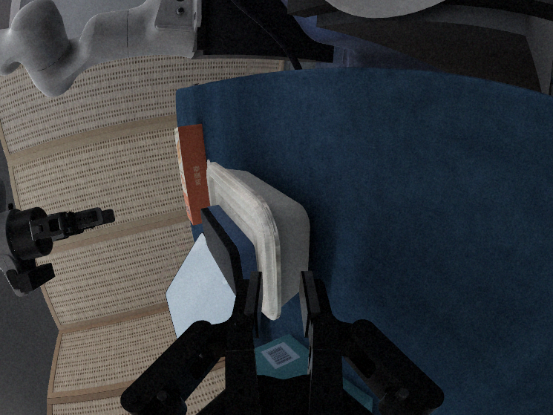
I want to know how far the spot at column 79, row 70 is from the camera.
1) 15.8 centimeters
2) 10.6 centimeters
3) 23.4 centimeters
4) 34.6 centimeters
4
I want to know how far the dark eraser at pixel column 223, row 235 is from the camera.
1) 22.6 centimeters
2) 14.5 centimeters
1
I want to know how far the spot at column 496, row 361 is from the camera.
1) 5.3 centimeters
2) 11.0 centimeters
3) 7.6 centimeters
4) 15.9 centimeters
3
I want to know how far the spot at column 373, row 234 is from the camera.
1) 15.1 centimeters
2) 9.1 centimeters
1
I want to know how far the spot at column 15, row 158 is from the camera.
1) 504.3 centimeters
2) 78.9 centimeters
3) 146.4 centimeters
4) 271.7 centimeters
2
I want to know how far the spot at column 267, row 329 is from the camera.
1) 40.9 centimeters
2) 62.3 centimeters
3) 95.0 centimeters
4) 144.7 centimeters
1
